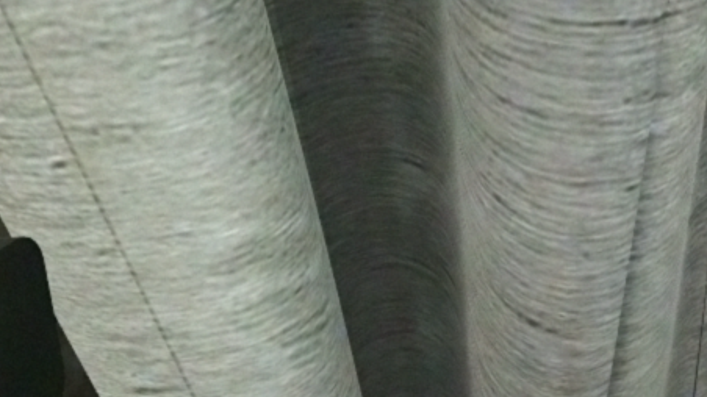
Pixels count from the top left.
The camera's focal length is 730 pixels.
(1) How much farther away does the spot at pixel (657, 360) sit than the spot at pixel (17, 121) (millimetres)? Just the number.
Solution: 75
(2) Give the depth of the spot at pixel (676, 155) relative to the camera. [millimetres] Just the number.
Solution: 187
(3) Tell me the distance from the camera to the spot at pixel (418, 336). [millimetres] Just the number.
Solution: 402
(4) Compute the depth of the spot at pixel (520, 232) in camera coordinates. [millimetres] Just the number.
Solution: 202
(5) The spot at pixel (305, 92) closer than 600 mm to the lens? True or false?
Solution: True
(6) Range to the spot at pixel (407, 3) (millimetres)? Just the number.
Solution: 270
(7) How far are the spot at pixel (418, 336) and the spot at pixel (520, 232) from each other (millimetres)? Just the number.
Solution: 211
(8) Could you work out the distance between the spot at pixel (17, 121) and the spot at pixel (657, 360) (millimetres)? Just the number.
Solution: 216
